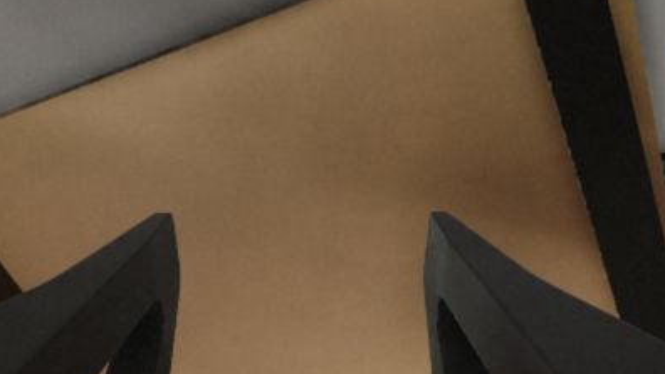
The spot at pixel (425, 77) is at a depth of 0.26 m.
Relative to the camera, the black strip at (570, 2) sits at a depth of 0.24 m.
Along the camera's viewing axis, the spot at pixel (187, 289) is 0.31 m out.
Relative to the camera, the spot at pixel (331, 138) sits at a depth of 0.27 m.
